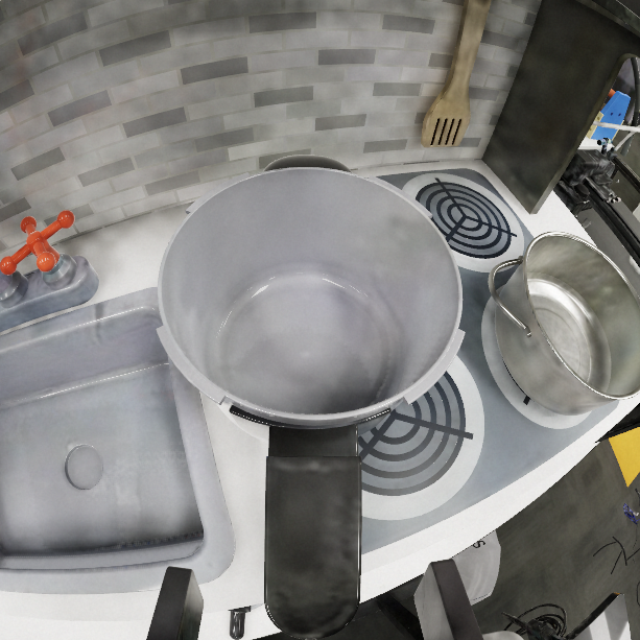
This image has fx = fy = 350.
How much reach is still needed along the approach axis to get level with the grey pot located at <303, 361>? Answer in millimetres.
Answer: 128 millimeters.
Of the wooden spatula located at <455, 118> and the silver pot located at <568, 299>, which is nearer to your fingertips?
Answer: The silver pot.
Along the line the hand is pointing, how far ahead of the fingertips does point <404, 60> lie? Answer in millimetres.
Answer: 186 millimeters.
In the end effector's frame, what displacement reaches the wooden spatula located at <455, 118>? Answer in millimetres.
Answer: 135 millimeters right; 194 millimeters up; 221 millimeters forward.
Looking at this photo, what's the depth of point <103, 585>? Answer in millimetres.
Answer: 140 millimeters.
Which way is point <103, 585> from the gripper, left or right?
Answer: Left.
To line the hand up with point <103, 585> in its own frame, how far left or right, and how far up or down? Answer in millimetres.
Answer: 109 millimeters left; 82 millimeters down.
